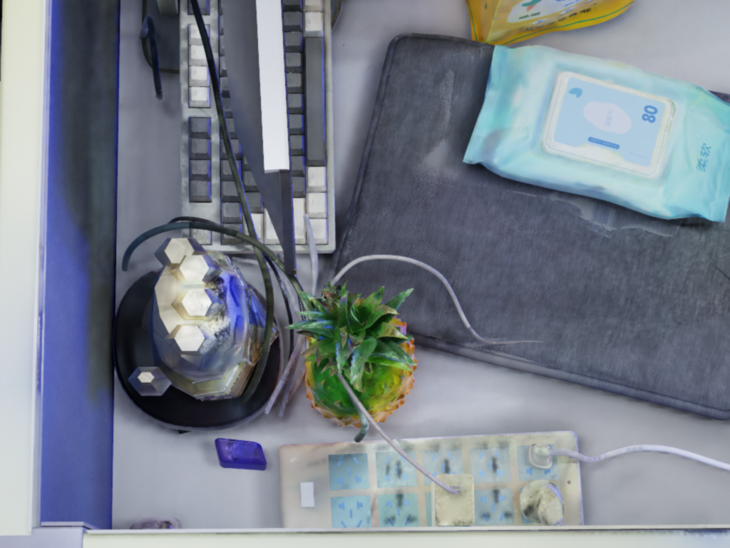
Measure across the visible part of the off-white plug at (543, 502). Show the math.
Physical size ≈ 3.9 cm
Edges: (518, 502), (564, 502)
Size in the image = 564 − 518 = 46 px
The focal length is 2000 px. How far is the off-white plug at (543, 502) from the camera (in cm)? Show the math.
Depth = focal length × physical size / size in the image = 2000 × 3.9 / 46 = 169.6 cm
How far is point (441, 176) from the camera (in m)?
1.792
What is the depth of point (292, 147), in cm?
177.8
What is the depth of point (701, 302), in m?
1.775
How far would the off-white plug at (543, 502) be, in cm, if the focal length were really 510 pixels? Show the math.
Depth = focal length × physical size / size in the image = 510 × 3.9 / 46 = 43.2 cm
